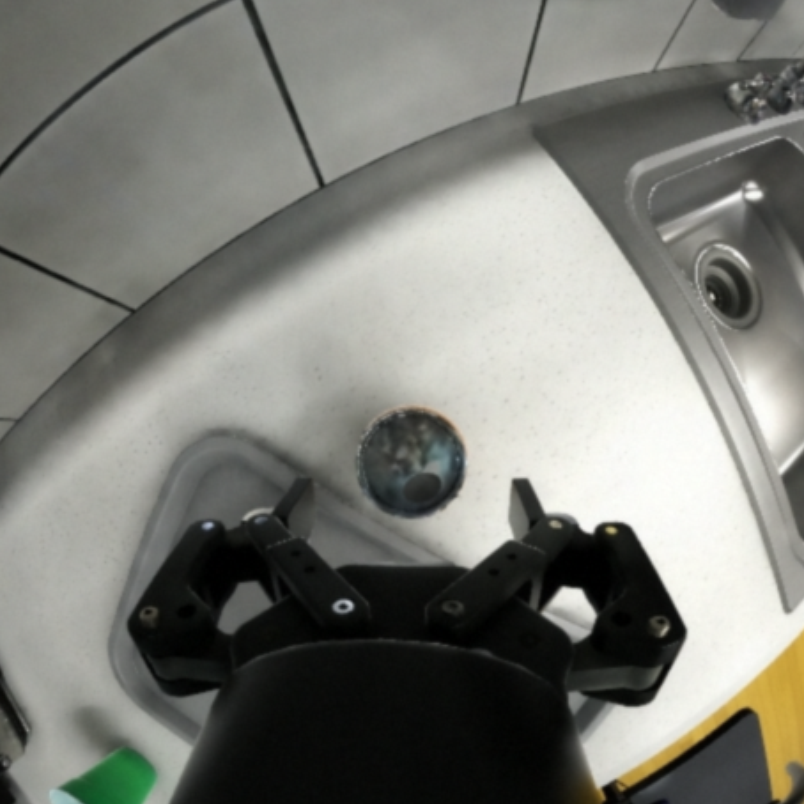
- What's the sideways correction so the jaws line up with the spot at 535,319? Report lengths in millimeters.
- 89 millimeters right
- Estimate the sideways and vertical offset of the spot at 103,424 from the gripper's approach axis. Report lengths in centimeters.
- 28.8 centimeters left / 1.1 centimeters down
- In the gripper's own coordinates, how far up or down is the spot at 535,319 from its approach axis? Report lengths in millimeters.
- 67 millimeters up
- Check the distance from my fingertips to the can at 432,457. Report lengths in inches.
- 0.8 inches
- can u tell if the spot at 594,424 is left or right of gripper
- right
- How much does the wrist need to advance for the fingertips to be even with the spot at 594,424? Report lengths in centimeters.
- 11.8 centimeters
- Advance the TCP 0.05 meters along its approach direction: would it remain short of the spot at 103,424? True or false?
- true
